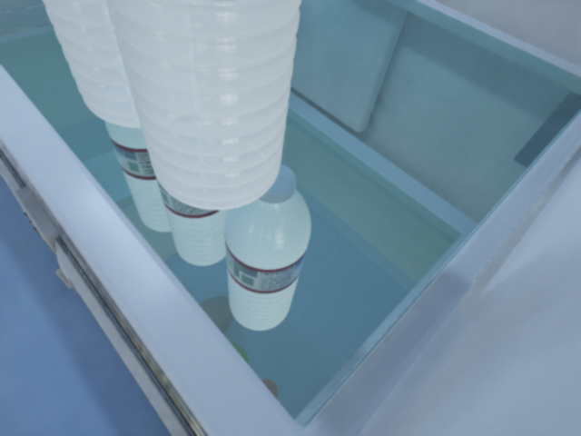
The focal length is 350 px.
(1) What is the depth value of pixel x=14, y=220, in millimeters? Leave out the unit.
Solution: 631
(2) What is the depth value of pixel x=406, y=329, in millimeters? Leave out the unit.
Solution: 143
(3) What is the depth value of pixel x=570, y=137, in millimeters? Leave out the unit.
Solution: 243
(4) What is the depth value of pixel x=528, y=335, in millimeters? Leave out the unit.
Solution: 76
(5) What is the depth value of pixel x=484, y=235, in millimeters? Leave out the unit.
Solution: 179
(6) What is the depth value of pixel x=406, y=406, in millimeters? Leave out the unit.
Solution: 121
